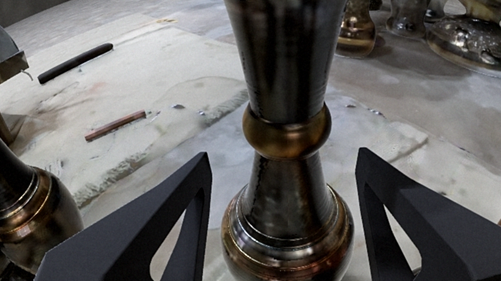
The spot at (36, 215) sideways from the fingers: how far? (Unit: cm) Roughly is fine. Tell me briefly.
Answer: Looks like 20 cm to the left.
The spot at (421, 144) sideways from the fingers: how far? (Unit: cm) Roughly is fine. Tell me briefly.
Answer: Looks like 23 cm to the right.
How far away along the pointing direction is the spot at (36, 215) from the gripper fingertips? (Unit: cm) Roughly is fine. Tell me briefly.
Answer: Approx. 2 cm.
